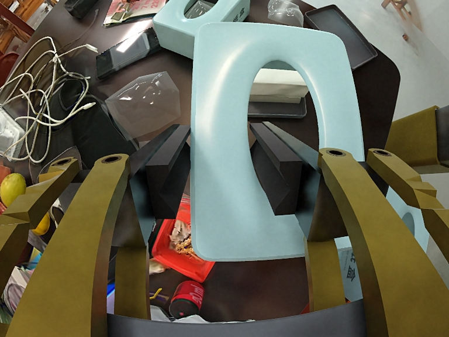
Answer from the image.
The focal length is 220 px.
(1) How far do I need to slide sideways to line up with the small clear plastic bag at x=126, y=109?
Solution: 150 millimetres left.
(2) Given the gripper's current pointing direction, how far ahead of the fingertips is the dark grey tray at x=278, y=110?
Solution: 221 millimetres.
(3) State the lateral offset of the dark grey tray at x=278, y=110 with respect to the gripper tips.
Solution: 98 millimetres right.
